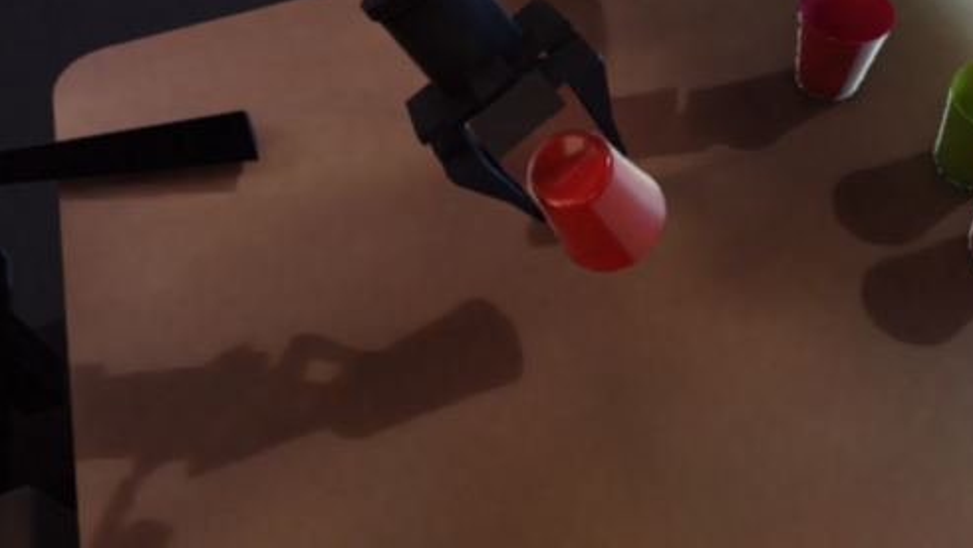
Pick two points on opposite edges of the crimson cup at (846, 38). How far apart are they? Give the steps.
Actual span ≈ 6.6 cm
Edge pixels: (798, 36), (881, 41)
Apparent span = √((881 − 798)² + (41 − 36)²) = 83 px
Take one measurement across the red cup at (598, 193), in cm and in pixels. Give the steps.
Actual span ≈ 6.5 cm
Edge pixels: (557, 236), (630, 162)
Apparent span = √((630 − 557)² + (236 − 162)²) = 104 px
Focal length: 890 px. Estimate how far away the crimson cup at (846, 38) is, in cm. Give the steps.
Distance from the camera = focal length × actual span ÷ apparent span = 890 × 6.6 ÷ 83 = 70.8 cm
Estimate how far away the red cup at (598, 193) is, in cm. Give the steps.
Distance from the camera = focal length × actual span ÷ apparent span = 890 × 6.5 ÷ 104 = 55.6 cm
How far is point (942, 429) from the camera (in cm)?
60.2
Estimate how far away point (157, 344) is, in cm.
64.4
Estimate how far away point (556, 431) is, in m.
0.60
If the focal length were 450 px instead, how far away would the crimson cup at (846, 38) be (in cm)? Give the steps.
Distance from the camera = focal length × actual span ÷ apparent span = 450 × 6.6 ÷ 83 = 35.8 cm
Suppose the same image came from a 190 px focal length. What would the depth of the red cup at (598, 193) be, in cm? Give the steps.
Distance from the camera = focal length × actual span ÷ apparent span = 190 × 6.5 ÷ 104 = 11.9 cm
